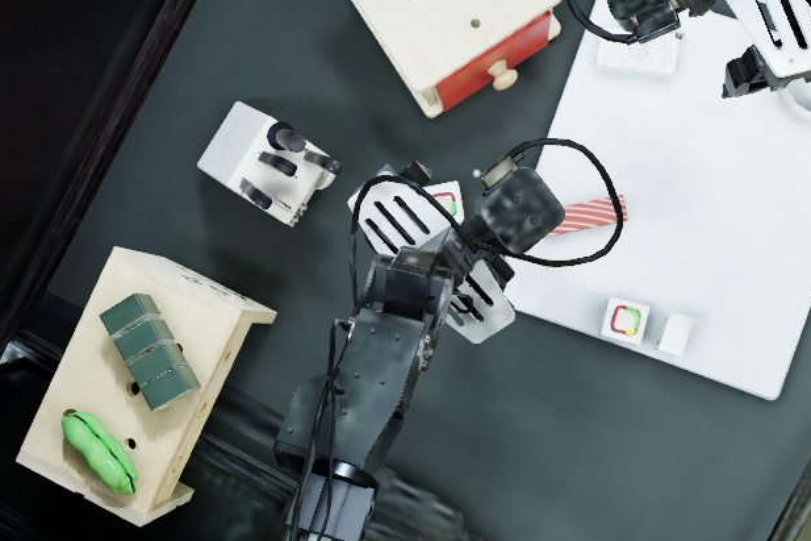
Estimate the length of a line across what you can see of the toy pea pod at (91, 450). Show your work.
Actual size ≈ 8.6 cm
Edges: (63, 417), (129, 494)
Size in pixels = √((129 − 63)² + (494 − 417)²) = 101 px
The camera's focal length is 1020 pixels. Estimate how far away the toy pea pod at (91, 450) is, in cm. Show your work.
Distance = focal length × actual size / size in pixels = 1020 × 8.6 / 101 = 86.9 cm
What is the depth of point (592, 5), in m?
0.961
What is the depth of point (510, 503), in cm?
95.9
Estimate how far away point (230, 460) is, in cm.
98.1
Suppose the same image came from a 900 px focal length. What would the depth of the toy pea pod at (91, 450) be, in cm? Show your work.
Distance = focal length × actual size / size in pixels = 900 × 8.6 / 101 = 76.6 cm
